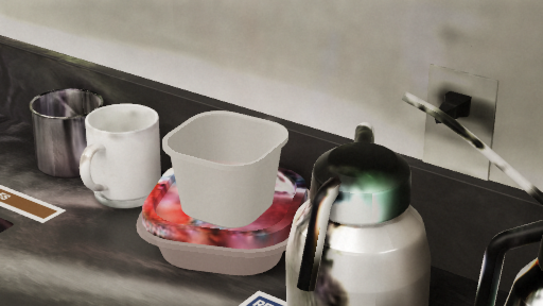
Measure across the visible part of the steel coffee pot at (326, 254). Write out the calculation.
Real size ≈ 10.5 cm
Opposite edges: (296, 214), (418, 214)
Apparent size = 418 - 296 = 122 px
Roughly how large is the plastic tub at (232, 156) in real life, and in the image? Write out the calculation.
Real size ≈ 11.0 cm
Opposite edges: (168, 154), (275, 181)
Apparent size = sqrt((275 - 168)^2 + (181 - 154)^2) = 110 px
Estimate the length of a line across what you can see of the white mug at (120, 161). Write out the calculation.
Real size ≈ 11.6 cm
Opposite edges: (120, 104), (120, 207)
Apparent size = 207 - 104 = 103 px
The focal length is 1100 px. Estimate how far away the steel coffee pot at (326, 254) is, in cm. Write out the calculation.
Distance from the camera = focal length * real size / apparent size = 1100 * 10.5 / 122 = 94.7 cm
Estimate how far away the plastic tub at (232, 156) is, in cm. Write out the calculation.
Distance from the camera = focal length * real size / apparent size = 1100 * 11.0 / 110 = 110.0 cm
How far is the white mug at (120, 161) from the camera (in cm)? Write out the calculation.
Distance from the camera = focal length * real size / apparent size = 1100 * 11.6 / 103 = 123.9 cm
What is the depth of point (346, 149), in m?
0.929
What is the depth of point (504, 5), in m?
0.954
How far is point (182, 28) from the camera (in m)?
1.190
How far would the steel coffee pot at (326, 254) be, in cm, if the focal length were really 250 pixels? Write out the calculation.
Distance from the camera = focal length * real size / apparent size = 250 * 10.5 / 122 = 21.5 cm
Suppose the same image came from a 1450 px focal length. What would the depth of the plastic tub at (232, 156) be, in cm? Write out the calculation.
Distance from the camera = focal length * real size / apparent size = 1450 * 11.0 / 110 = 145.0 cm
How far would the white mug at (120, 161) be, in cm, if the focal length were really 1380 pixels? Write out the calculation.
Distance from the camera = focal length * real size / apparent size = 1380 * 11.6 / 103 = 155.4 cm
